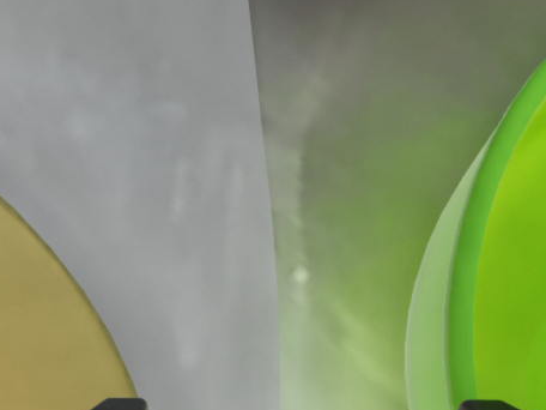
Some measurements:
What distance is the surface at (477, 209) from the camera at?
0.122m, roughly.

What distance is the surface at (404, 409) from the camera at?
0.188m, roughly.

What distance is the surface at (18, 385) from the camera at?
0.161m, roughly.

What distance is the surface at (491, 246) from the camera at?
0.187m, roughly.

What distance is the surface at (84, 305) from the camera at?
0.165m, roughly.

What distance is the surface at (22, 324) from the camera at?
0.163m, roughly.

